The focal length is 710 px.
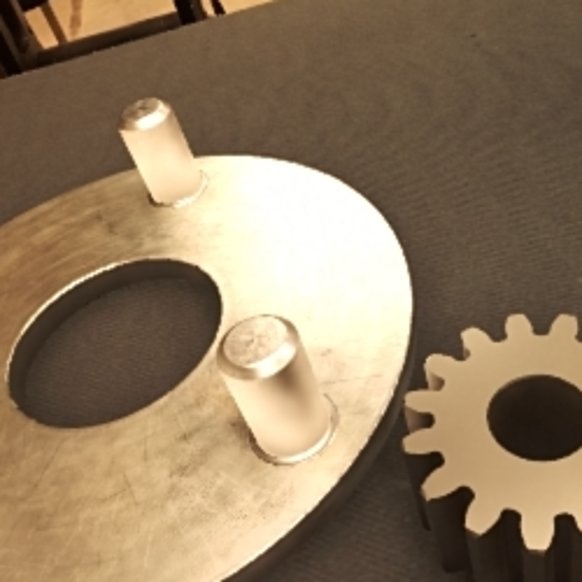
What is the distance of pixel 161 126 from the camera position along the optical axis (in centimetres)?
18.4

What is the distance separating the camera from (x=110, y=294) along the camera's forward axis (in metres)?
0.191

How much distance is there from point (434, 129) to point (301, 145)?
0.041m

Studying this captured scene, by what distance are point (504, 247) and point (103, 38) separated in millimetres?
533

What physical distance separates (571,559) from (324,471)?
0.146ft

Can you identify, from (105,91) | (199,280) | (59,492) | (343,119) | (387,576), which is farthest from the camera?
(105,91)

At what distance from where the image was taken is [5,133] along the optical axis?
27.4 cm

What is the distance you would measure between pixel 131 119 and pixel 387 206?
0.226ft

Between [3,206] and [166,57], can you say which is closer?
[3,206]

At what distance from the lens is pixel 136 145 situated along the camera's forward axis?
186 mm

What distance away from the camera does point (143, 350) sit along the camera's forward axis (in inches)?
6.80

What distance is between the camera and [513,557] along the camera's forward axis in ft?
0.340

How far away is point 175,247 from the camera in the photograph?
18.4cm

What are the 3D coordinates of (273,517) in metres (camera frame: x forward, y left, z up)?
(0.122, 0.003, -0.039)

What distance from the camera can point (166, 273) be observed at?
0.614 feet

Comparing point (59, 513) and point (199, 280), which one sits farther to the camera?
point (199, 280)

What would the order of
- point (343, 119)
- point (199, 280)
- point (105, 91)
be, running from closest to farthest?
point (199, 280)
point (343, 119)
point (105, 91)

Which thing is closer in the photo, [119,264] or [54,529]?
[54,529]

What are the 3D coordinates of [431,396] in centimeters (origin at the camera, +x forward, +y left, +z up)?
(10.9, -2.2, -1.7)

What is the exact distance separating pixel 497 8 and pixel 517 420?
18.8cm

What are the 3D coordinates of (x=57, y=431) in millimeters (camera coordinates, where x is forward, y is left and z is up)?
(150, 47, -29)

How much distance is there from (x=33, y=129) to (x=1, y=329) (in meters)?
0.117

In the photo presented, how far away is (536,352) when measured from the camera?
0.360 ft
